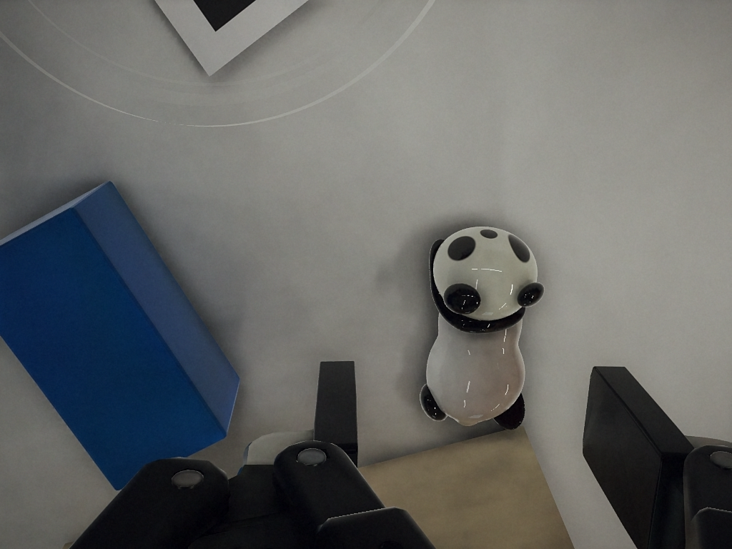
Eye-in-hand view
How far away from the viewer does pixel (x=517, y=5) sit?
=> Roughly 177 millimetres.
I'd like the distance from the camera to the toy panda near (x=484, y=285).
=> Roughly 176 millimetres.
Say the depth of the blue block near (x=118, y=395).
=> Roughly 173 millimetres.
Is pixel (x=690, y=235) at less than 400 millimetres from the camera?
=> Yes.
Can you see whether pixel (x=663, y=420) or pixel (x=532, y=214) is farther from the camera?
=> Pixel (x=532, y=214).
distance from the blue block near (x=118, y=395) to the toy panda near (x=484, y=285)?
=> Roughly 84 millimetres.
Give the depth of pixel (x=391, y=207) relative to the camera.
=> Roughly 192 millimetres.
